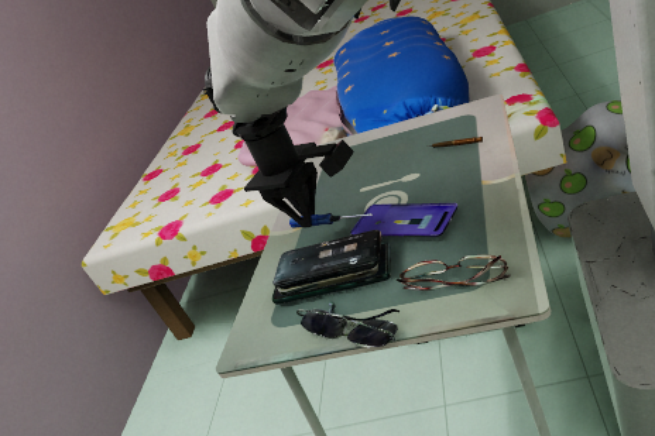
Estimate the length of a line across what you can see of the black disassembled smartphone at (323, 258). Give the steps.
True span ≈ 14.7 cm
Edges: (275, 271), (380, 245)
Apparent span = √((380 − 275)² + (271 − 245)²) = 108 px
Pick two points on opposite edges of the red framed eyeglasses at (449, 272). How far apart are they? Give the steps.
True span ≈ 13.1 cm
Edges: (399, 277), (508, 267)
Apparent span = √((508 − 399)² + (277 − 267)²) = 109 px
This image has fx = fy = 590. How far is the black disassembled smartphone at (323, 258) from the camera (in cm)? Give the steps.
Distance from the camera = focal length × true span / apparent span = 590 × 14.7 / 108 = 80.3 cm
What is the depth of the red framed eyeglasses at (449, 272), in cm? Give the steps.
Distance from the camera = focal length × true span / apparent span = 590 × 13.1 / 109 = 70.9 cm
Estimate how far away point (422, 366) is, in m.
1.379
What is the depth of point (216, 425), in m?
1.466
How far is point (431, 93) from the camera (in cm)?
125.0
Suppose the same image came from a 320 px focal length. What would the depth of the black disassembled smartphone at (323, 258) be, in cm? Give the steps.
Distance from the camera = focal length × true span / apparent span = 320 × 14.7 / 108 = 43.6 cm
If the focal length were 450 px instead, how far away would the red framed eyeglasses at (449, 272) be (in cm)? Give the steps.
Distance from the camera = focal length × true span / apparent span = 450 × 13.1 / 109 = 54.1 cm
